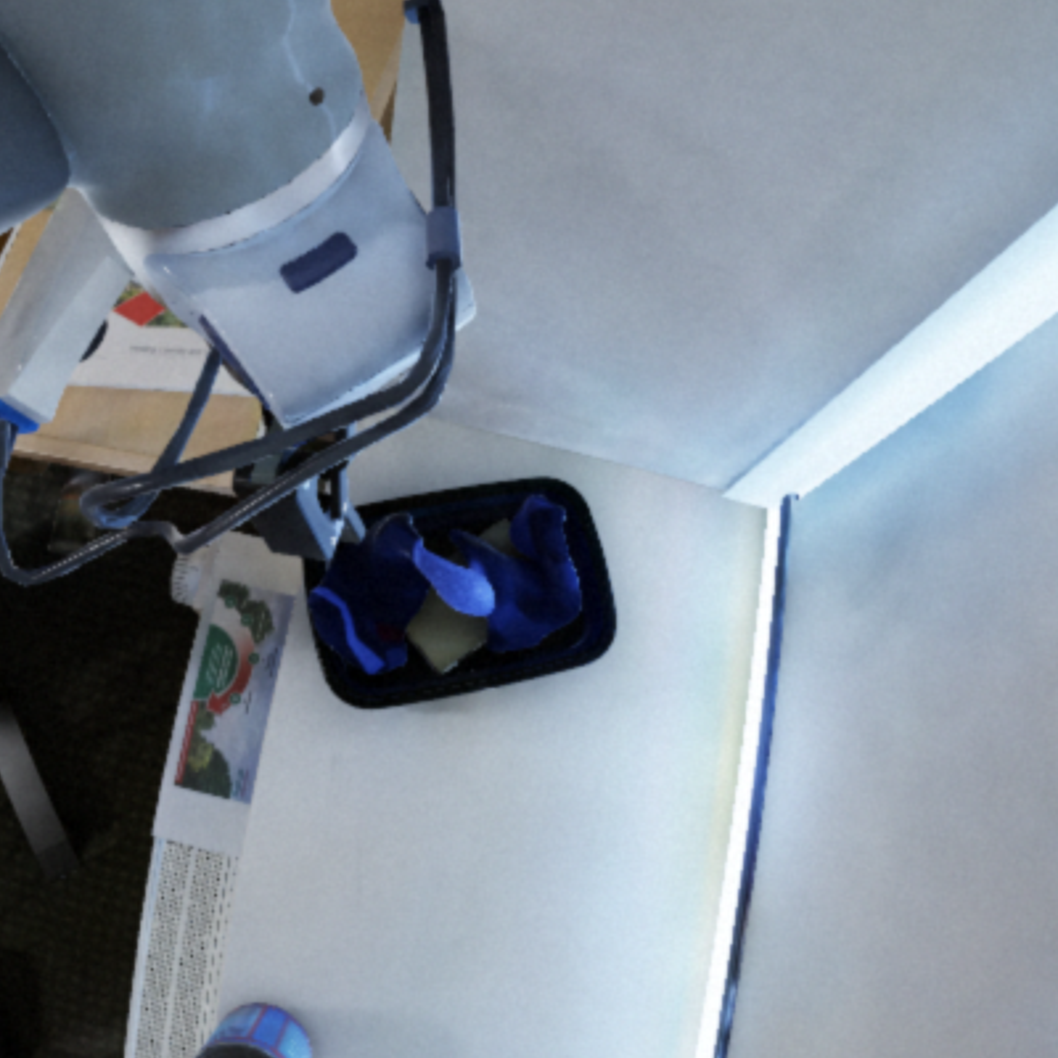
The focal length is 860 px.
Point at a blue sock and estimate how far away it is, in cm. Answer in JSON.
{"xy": [390, 596], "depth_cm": 60.9}
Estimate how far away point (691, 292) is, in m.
0.48
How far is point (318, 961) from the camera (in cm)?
56.3
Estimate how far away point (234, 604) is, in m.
0.77
